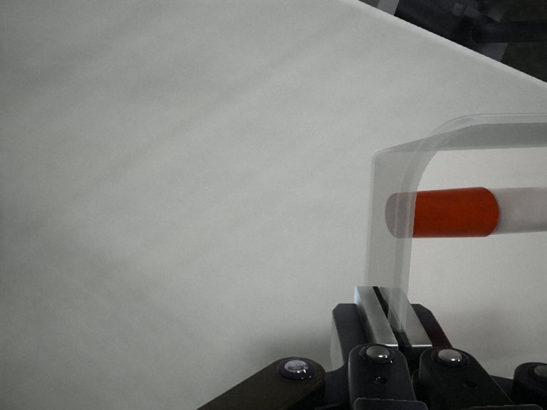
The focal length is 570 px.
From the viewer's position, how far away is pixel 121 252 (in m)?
0.249

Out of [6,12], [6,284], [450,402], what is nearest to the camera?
[450,402]

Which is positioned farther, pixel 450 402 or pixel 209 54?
pixel 209 54

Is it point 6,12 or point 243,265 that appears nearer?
point 6,12

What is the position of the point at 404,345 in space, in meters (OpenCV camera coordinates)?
(0.029, 0.032, 0.127)

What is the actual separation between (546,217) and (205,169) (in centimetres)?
13.8

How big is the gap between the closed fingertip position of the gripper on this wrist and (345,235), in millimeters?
113

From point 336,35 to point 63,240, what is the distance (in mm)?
148

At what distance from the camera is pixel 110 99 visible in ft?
0.764

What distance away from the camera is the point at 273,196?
0.262 meters

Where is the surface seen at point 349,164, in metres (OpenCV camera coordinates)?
(0.036, -0.019, 0.268)

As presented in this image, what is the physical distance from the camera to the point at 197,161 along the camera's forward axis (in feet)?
0.816

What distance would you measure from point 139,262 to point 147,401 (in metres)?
0.070

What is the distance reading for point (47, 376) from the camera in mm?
253

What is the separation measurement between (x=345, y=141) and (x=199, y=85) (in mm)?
72

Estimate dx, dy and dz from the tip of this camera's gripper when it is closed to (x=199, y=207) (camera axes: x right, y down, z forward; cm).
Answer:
(-6.3, -3.2, 8.8)

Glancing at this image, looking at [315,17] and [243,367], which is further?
[243,367]

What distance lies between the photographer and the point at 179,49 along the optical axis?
0.773 ft

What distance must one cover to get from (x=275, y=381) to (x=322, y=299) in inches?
6.87

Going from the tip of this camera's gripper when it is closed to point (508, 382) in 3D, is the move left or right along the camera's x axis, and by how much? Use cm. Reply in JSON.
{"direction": "right", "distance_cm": 2.0}

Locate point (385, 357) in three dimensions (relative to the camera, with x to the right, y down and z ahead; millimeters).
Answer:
(23, 32, 117)

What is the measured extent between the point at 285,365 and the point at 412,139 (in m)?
0.185

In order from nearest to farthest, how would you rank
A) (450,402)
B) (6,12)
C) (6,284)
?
(450,402) < (6,12) < (6,284)

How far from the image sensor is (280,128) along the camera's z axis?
0.255 meters

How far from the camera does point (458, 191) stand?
0.560ft

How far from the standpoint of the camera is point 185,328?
266 millimetres

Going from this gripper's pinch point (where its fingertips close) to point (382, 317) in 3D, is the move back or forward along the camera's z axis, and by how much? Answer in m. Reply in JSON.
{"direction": "back", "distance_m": 0.025}
